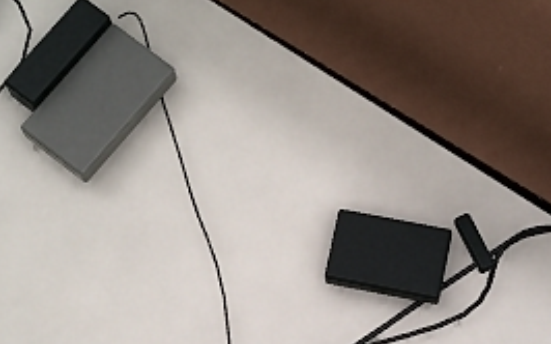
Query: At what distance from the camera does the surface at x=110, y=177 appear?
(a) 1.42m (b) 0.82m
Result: (a)
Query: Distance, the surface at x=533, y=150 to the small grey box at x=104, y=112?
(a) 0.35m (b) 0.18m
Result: (a)
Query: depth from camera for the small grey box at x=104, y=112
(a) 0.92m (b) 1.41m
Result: (b)
